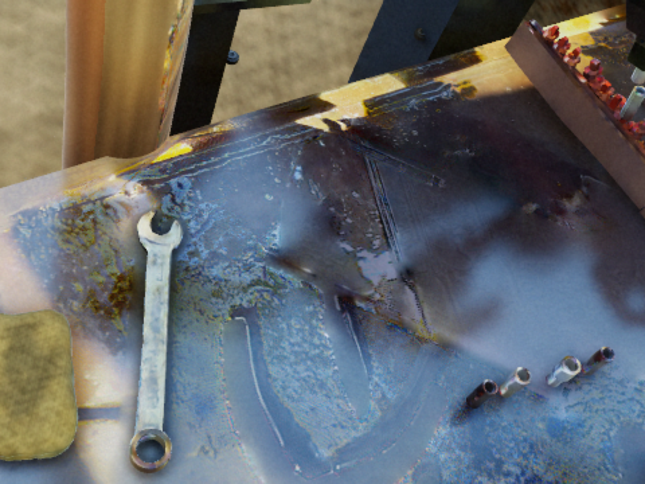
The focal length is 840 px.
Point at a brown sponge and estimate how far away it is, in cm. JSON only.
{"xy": [46, 416], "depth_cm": 55.8}
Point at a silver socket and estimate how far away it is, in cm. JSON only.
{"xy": [567, 369], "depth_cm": 66.5}
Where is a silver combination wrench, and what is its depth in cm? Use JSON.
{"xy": [157, 336], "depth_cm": 61.9}
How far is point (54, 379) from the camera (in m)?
0.573
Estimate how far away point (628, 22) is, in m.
0.686
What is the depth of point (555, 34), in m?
0.823
